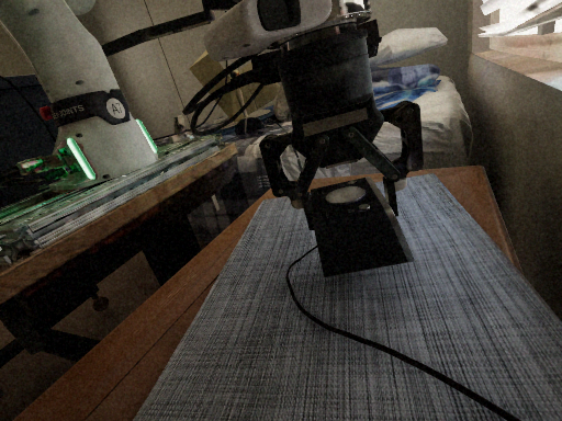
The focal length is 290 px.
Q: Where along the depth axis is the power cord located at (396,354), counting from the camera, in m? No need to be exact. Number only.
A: 0.20
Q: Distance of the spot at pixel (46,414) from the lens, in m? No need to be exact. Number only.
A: 0.26
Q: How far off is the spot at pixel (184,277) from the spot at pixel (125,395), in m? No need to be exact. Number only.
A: 0.17
